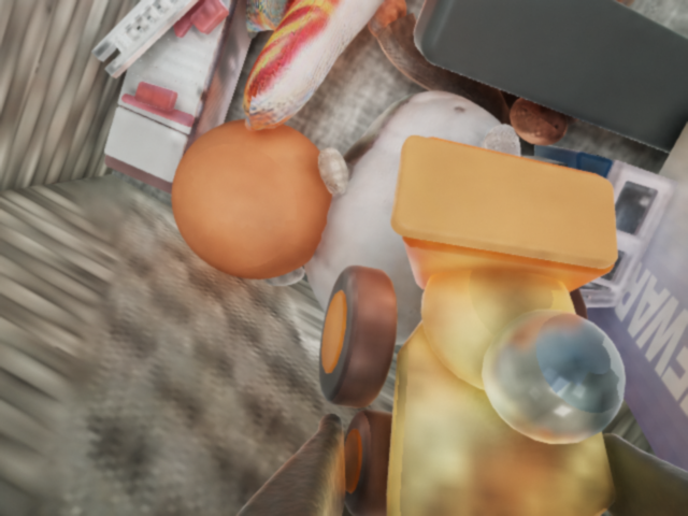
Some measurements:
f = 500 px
* **fingertip line-up move for the orange ball at (278,213):** 0.067 m left and 0.075 m up
* **lens-to-orange ball at (278,213) distance:** 0.224 m
